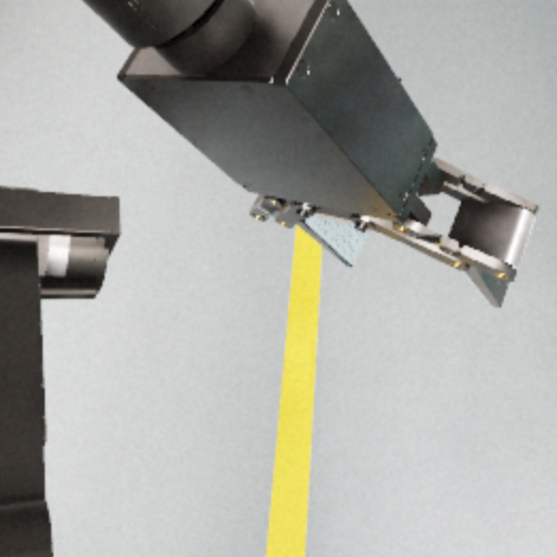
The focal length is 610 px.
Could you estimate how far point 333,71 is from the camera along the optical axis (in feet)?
0.621

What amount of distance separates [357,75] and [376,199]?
2.04 inches

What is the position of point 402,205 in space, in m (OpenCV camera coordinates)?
(0.049, -0.030, 0.239)

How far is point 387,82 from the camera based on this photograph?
0.698 ft

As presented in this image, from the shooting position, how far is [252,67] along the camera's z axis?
0.186 metres

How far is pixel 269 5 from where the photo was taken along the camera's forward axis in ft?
0.641

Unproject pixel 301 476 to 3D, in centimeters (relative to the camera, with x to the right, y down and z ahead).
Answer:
(4.8, 39.9, 135.2)

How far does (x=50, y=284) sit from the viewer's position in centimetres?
43.1

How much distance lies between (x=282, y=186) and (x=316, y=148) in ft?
0.196

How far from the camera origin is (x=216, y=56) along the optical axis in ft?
0.634

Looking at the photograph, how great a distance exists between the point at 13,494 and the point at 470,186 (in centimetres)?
25.1

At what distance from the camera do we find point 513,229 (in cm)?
25.9

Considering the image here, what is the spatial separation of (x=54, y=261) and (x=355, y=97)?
301 mm

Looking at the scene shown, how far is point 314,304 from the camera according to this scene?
154.9 cm

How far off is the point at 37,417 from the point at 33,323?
0.219 ft

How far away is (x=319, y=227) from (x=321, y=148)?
0.141m

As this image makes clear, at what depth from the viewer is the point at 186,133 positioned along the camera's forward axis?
258 mm

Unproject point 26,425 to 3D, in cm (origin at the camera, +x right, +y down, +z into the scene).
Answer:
(-12.8, 7.2, 32.7)
